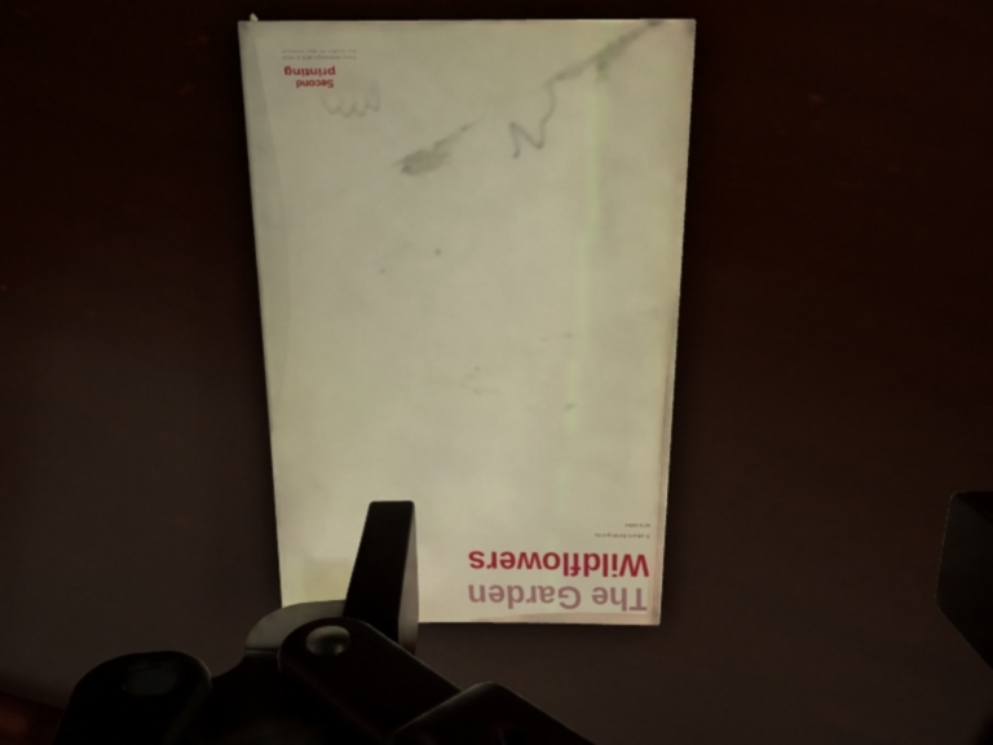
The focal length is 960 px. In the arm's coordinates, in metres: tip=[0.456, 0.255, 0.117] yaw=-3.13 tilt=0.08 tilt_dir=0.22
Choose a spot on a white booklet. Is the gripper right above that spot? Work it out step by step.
White booklet: at (471, 371)
Where the gripper would land: (614, 325)
Gap right in the picture ≈ -0.042 m
Gap up in the picture ≈ -0.016 m
Picture right, in the arm's axes = (cos(yaw), sin(yaw)) = (cos(-3.13), sin(-3.13)) = (-1.000, -0.012)
Picture up, in the arm's axes = (-sin(yaw), cos(yaw)) = (0.012, -1.000)
Move = gap right × picture right + gap up × picture up = -0.042 × (-1.000, -0.012) + (-0.016) × (0.012, -1.000) = (0.042, 0.017) m
Goal = tip + move = (0.456, 0.255) + (0.042, 0.017) = (0.498, 0.272) m
Distance to move = √(0.042² + 0.017²) = 0.045 m
Lined up (within 0.02 m)? 0.045 ≥ 0.02, so no
